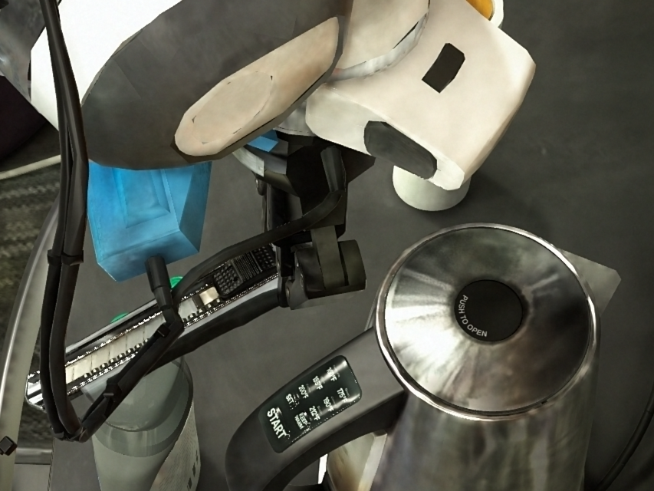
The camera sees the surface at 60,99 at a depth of 0.576 m.
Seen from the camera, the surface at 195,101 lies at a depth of 0.618 m.
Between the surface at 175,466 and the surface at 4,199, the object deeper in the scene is the surface at 4,199.
